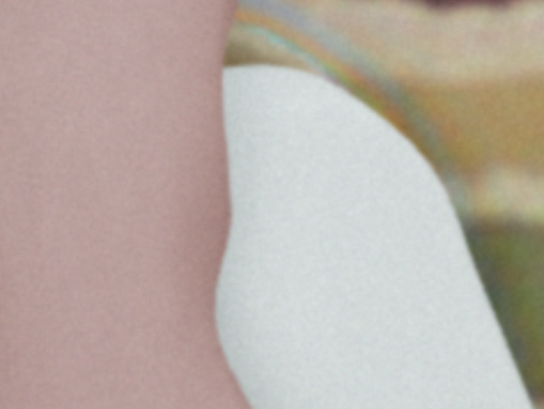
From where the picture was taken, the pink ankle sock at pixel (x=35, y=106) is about 11.6 cm away.
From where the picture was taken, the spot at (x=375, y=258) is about 13.6 cm away.
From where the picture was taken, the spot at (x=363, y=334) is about 13.5 cm away.
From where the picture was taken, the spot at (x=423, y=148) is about 15.6 cm away.
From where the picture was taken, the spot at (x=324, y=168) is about 13.6 cm away.
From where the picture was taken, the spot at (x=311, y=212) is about 13.5 cm away.
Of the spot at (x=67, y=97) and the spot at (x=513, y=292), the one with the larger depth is the spot at (x=513, y=292).
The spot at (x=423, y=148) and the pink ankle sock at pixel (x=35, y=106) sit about 6.0 cm from each other.
